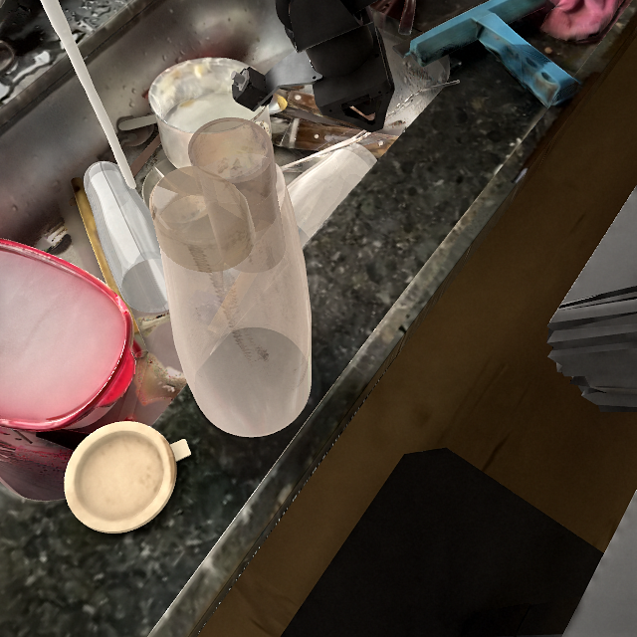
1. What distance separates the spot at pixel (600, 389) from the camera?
The distance between the lens and the spot at pixel (600, 389) is 15.4 centimetres.
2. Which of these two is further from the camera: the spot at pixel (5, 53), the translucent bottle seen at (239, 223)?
Out of the spot at pixel (5, 53) and the translucent bottle seen at (239, 223), the one further from the camera is the spot at pixel (5, 53).
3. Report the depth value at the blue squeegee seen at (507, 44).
In this image, the depth of the blue squeegee seen at (507, 44) is roughly 60.9 centimetres.
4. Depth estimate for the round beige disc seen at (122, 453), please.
The round beige disc seen at (122, 453) sits 47.1 centimetres from the camera.
